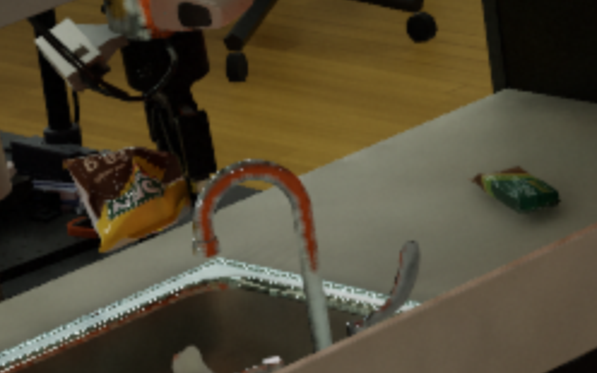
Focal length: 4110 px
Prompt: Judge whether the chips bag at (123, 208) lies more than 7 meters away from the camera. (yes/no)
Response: No.

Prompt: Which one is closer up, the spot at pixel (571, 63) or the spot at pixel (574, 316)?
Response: The spot at pixel (574, 316).

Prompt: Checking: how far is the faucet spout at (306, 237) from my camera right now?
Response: 3.51 meters.

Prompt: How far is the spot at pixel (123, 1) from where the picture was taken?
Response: 3.60 meters.

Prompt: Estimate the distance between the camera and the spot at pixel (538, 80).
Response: 4.38 meters.

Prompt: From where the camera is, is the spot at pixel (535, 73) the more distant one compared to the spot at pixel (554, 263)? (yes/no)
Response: Yes.

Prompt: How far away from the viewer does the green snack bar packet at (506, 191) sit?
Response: 4.04 meters.

